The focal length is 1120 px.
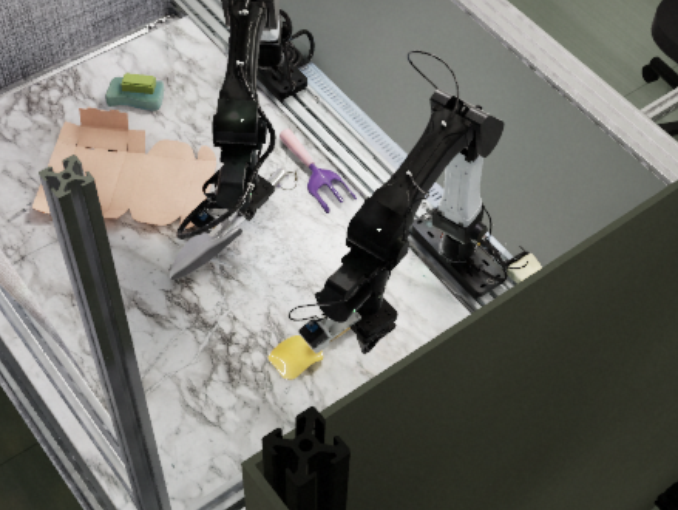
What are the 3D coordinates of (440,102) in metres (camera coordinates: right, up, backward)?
(0.151, 0.225, -1.656)

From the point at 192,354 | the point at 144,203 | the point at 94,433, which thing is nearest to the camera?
the point at 94,433

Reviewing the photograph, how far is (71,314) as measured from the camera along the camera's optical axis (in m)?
1.979

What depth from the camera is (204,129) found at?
225.2 centimetres

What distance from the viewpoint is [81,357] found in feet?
6.323

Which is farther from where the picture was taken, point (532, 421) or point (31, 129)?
point (31, 129)

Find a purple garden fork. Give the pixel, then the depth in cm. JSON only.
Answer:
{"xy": [325, 175], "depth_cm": 216.3}

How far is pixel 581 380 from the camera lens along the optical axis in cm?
104.6

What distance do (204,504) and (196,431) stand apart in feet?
1.653

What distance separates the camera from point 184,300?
2.003m

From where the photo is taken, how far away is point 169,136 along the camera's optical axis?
2237 mm

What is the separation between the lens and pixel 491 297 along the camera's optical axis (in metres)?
2.024

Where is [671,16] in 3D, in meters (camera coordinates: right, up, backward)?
(0.868, 0.624, -2.912)

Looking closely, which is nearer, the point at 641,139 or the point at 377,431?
the point at 377,431

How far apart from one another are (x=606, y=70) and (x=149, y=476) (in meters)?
2.626

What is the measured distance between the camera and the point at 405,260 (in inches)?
81.51

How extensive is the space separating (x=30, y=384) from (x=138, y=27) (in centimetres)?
92.9

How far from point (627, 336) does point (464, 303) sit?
1000 mm
